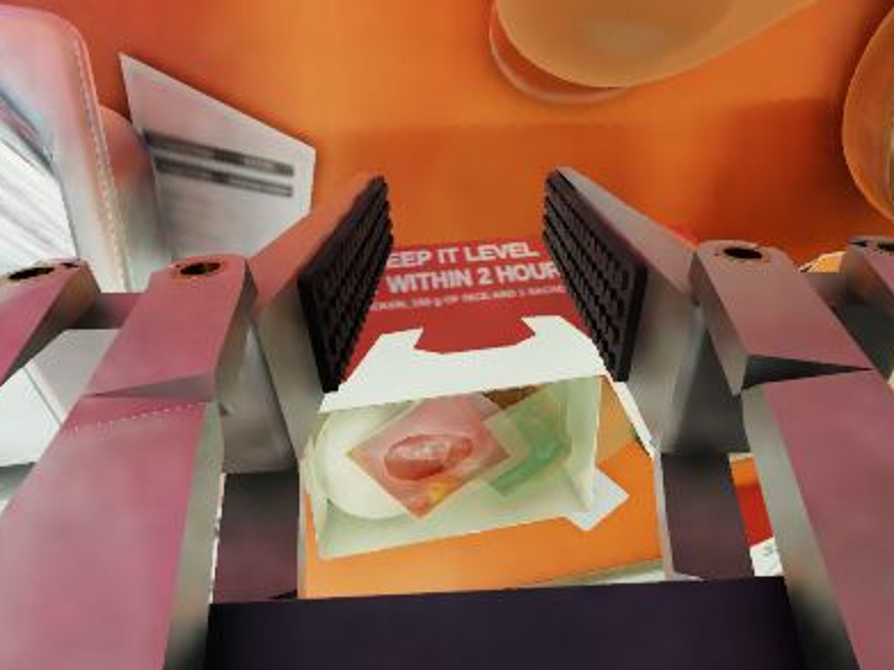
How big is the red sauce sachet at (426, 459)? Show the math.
True size ≈ 8.9 cm
Edges: (379, 491), (502, 409)
Size in the image = √((502 - 379)² + (491 - 409)²) = 148 px
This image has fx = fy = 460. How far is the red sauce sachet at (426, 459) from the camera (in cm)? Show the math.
Distance = focal length · true size / size in the image = 460 · 8.9 / 148 = 27.7 cm
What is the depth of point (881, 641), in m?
0.017
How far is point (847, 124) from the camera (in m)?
0.255
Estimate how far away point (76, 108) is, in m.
0.129
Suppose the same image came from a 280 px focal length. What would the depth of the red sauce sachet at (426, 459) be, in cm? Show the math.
Distance = focal length · true size / size in the image = 280 · 8.9 / 148 = 16.8 cm
